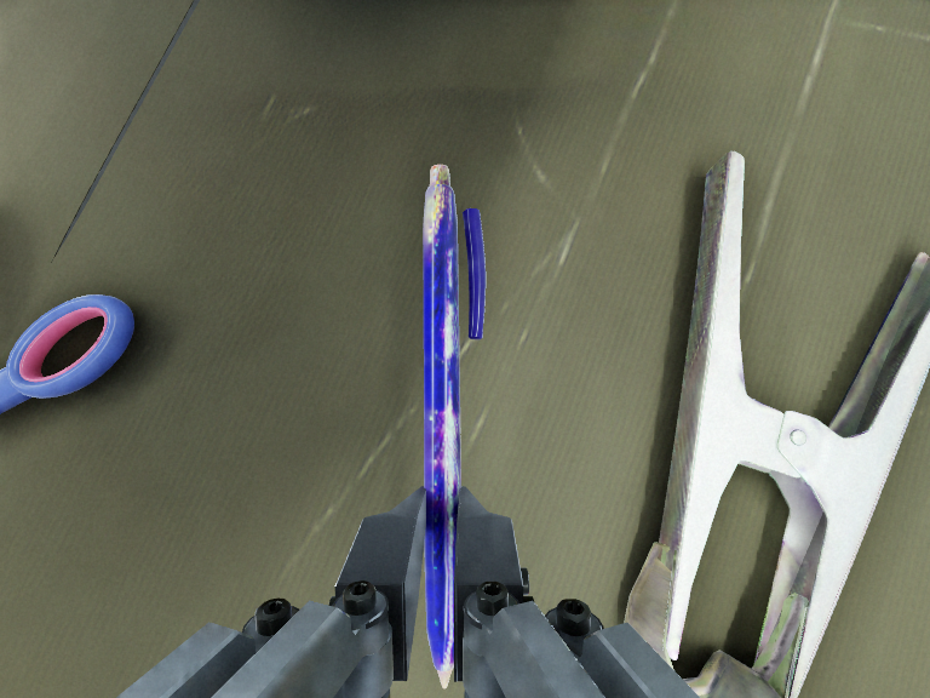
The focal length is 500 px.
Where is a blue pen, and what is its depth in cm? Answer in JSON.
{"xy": [443, 393], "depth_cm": 14.5}
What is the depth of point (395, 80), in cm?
22.8
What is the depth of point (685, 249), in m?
0.218
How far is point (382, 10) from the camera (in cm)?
23.3
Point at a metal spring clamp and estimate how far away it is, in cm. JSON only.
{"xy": [850, 456], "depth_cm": 18.3}
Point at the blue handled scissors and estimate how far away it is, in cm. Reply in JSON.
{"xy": [109, 344], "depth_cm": 19.5}
